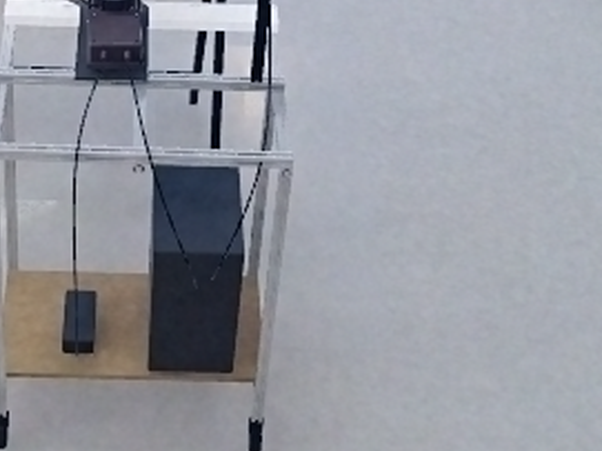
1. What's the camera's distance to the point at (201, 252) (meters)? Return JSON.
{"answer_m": 2.51}
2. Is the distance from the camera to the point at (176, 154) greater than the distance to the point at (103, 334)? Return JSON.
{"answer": false}
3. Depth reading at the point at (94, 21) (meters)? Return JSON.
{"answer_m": 2.49}
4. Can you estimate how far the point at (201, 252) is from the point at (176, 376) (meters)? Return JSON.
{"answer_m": 0.30}
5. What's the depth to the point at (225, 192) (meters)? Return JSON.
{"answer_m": 2.64}
